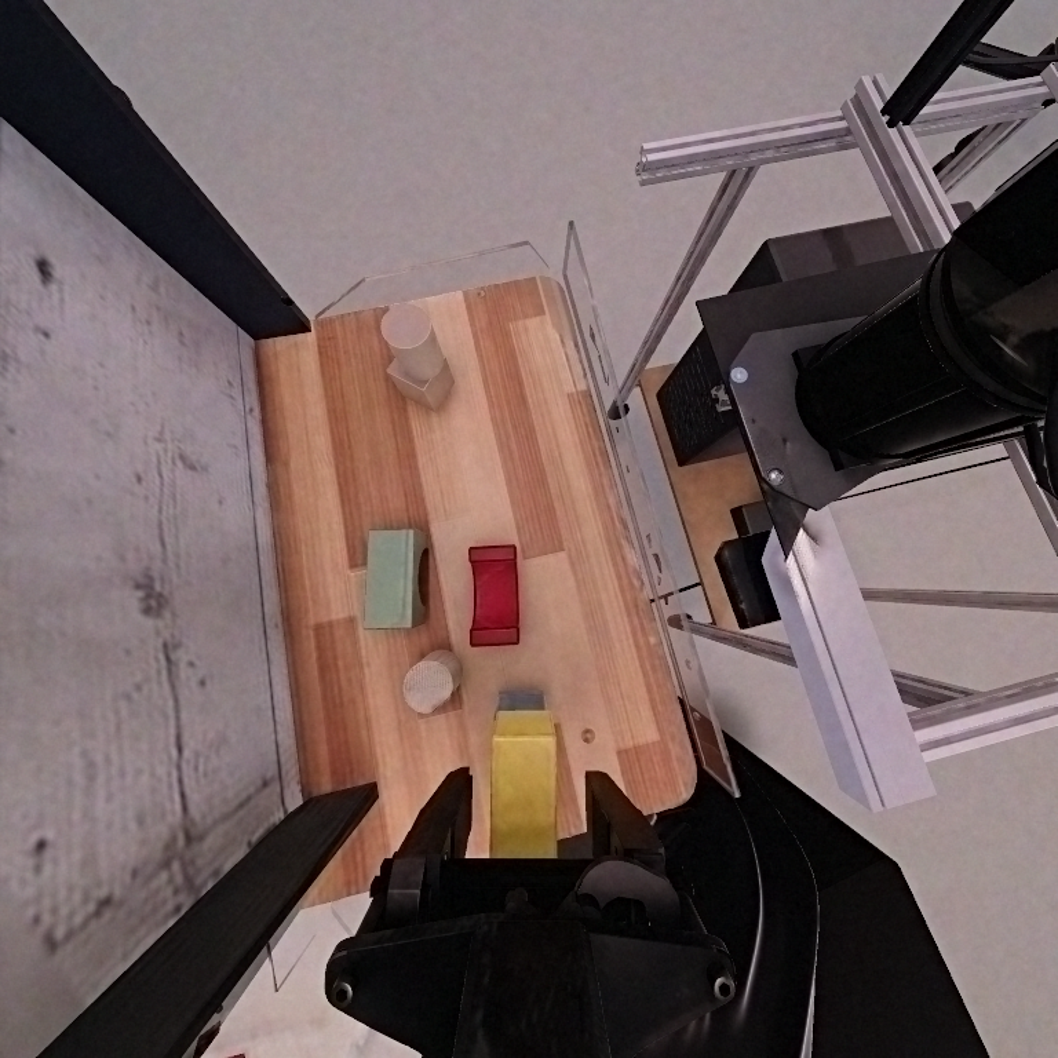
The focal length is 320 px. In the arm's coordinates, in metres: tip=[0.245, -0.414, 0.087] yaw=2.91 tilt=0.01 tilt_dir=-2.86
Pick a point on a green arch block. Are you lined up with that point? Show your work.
Green arch block: pixel (397, 582)
Where the gripper would land: (528, 771)
Error right in the picture ≈ -0.079 m
Error up in the picture ≈ 0.095 m
Picture right, in the arm's axes = (cos(yaw), sin(yaw)) = (cos(2.91), sin(2.91)) = (-0.973, 0.230)
Picture up, in the arm's axes = (-sin(yaw), cos(yaw)) = (-0.230, -0.973)
Move = error right × picture right + error up × picture up = -0.079 × (-0.973, 0.230) + 0.095 × (-0.230, -0.973) = (0.055, -0.111) m
Target = tip + move = (0.245, -0.414) + (0.055, -0.111) = (0.300, -0.525) m
Distance to move = √(0.055² + (-0.111)²) = 0.124 m
Lined up (within 0.02 m)? 0.124 ≥ 0.02, so no
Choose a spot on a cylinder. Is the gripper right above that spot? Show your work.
Cylinder: pixel (440, 677)
Where the gripper would land: (528, 771)
Error right in the picture ≈ -0.050 m
Error up in the picture ≈ 0.042 m
Picture right, in the arm's axes = (cos(yaw), sin(yaw)) = (cos(2.91), sin(2.91)) = (-0.973, 0.230)
Picture up, in the arm's axes = (-sin(yaw), cos(yaw)) = (-0.230, -0.973)
Move = error right × picture right + error up × picture up = -0.050 × (-0.973, 0.230) + 0.042 × (-0.230, -0.973) = (0.039, -0.052) m
Target = tip + move = (0.245, -0.414) + (0.039, -0.052) = (0.284, -0.466) m
Distance to move = √(0.039² + (-0.052)²) = 0.065 m
Lined up (within 0.02 m)? 0.065 ≥ 0.02, so no
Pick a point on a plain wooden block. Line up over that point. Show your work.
Plain wooden block: pixel (416, 390)
Where the gripper would land: (528, 771)
Error right in the picture ≈ -0.076 m
Error up in the picture ≈ 0.223 m
Picture right, in the arm's axes = (cos(yaw), sin(yaw)) = (cos(2.91), sin(2.91)) = (-0.973, 0.230)
Picture up, in the arm's axes = (-sin(yaw), cos(yaw)) = (-0.230, -0.973)
Move = error right × picture right + error up × picture up = -0.076 × (-0.973, 0.230) + 0.223 × (-0.230, -0.973) = (0.023, -0.234) m
Target = tip + move = (0.245, -0.414) + (0.023, -0.234) = (0.268, -0.648) m
Distance to move = √(0.023² + (-0.234)²) = 0.235 m
Lined up already (within 0.02 m)? 0.235 ≥ 0.02, so no
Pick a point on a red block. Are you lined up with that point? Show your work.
Red block: pixel (493, 617)
Where the gripper would land: (528, 771)
Error right in the picture ≈ -0.021 m
Error up in the picture ≈ 0.073 m
Picture right, in the arm's axes = (cos(yaw), sin(yaw)) = (cos(2.91), sin(2.91)) = (-0.973, 0.230)
Picture up, in the arm's axes = (-sin(yaw), cos(yaw)) = (-0.230, -0.973)
Move = error right × picture right + error up × picture up = -0.021 × (-0.973, 0.230) + 0.073 × (-0.230, -0.973) = (0.004, -0.076) m
Target = tip + move = (0.245, -0.414) + (0.004, -0.076) = (0.249, -0.490) m
Distance to move = √(0.004² + (-0.076)²) = 0.076 m
Lined up (within 0.02 m)? 0.076 ≥ 0.02, so no
